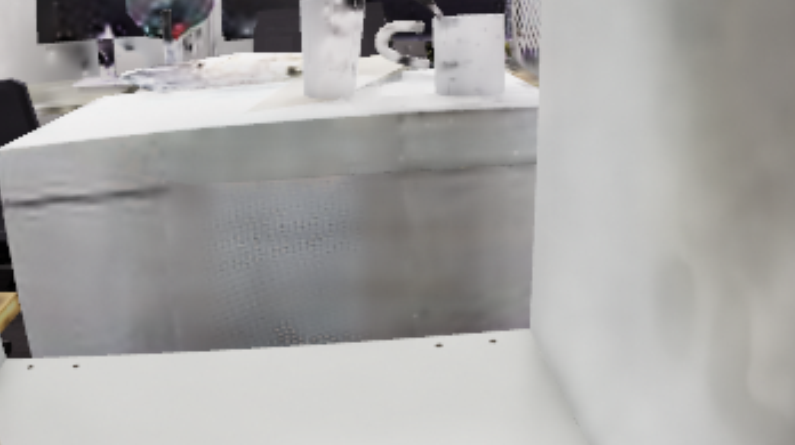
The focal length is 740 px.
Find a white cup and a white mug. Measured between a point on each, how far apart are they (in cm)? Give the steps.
White cup: pixel (323, 69), depth ≈ 66.5 cm
White mug: pixel (471, 44), depth ≈ 64.1 cm
Offset in the image plane ≈ 13.8 cm
Depth offset = 66.5 - 64.1 = 2.4 cm
Distance = sqrt(offset in the image plane^2 + depth offset^2) = sqrt(13.8^2 + 2.4^2) = 14.0 cm
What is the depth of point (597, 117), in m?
0.31
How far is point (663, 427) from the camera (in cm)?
25.4
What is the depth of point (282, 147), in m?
0.58
